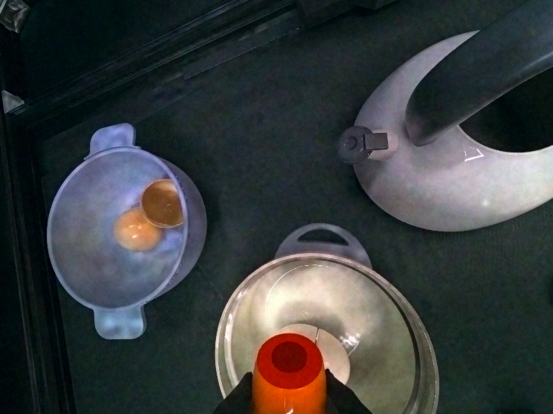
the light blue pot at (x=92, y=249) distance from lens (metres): 0.18
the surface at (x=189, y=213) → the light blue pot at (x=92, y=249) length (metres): 0.12
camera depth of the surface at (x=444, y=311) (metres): 0.15
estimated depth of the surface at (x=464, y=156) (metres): 0.10
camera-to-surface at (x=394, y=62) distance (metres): 0.17
